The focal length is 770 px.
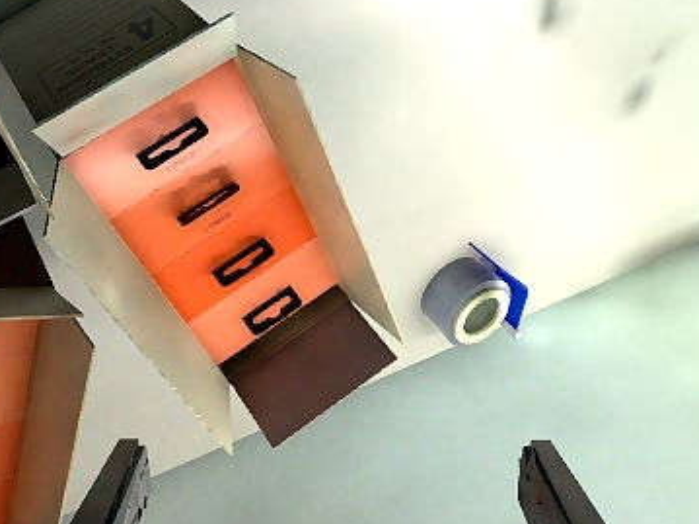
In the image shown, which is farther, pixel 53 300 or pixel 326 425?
pixel 326 425

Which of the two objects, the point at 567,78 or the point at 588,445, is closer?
the point at 567,78

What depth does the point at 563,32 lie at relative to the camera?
2.699 ft

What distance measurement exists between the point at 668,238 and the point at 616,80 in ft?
1.221

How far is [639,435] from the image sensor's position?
93.8 centimetres

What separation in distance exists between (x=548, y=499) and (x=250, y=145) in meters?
0.342

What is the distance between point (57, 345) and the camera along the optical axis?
430 millimetres

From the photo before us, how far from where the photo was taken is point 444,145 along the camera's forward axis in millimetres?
821

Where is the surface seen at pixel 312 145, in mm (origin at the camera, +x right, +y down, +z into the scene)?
(-20, -63, 415)

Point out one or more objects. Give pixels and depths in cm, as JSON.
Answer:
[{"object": "tape dispenser", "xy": [466, 285], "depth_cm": 90.6}, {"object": "brown carton", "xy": [320, 359], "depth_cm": 55.0}]

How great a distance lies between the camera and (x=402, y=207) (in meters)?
0.839

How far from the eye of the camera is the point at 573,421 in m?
0.952

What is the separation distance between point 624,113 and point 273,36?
1.675 ft

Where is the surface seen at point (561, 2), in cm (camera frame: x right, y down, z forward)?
(21.7, -26.6, 79.7)

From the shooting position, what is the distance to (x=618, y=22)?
33.84 inches

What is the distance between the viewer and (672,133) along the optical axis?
3.404 feet

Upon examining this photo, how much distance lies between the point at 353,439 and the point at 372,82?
431 millimetres

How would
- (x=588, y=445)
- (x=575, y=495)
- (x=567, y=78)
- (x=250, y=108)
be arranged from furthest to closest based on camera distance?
(x=588, y=445), (x=567, y=78), (x=250, y=108), (x=575, y=495)
